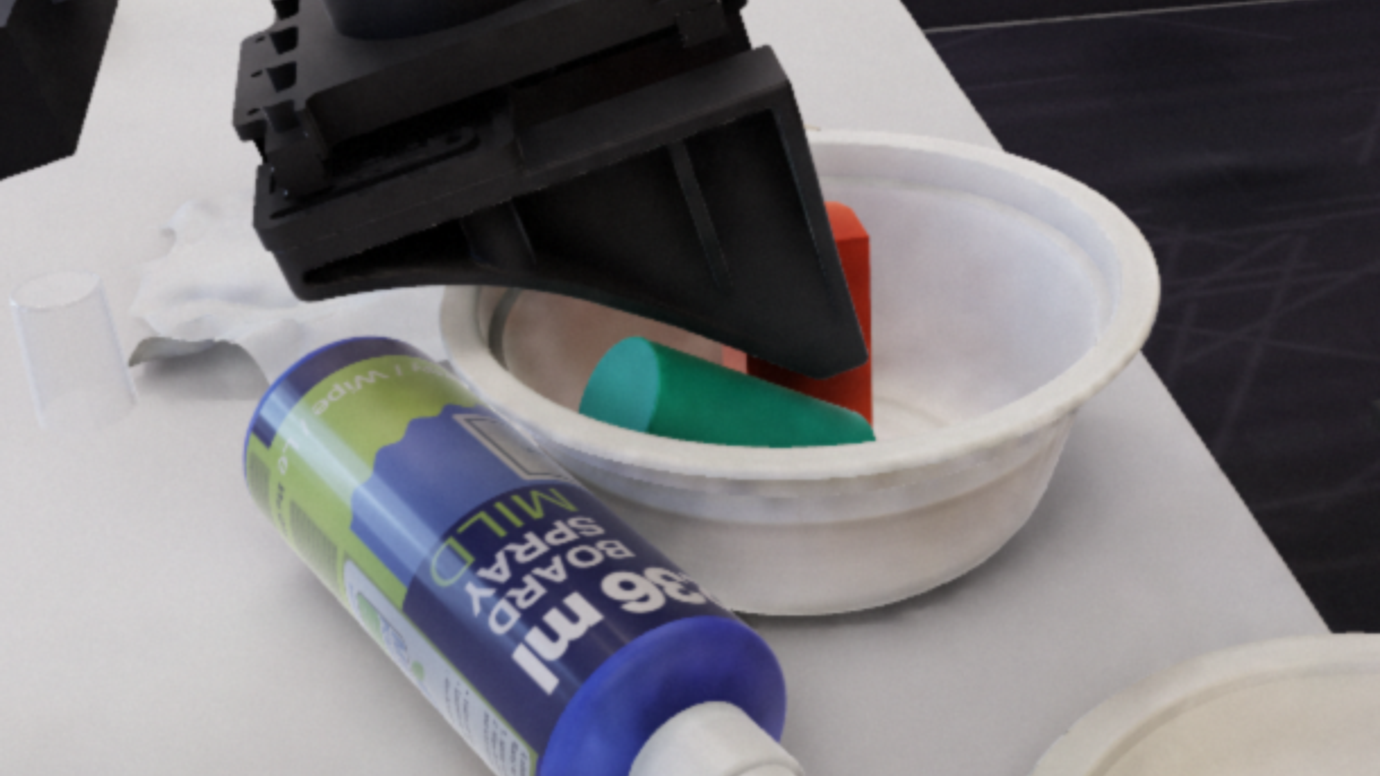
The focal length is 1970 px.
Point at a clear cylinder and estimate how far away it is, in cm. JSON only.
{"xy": [53, 338], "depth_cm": 47.8}
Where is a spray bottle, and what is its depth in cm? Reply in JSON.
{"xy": [654, 725], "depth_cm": 33.6}
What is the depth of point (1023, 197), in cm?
46.9
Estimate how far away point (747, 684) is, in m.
0.35
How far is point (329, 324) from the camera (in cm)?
52.1
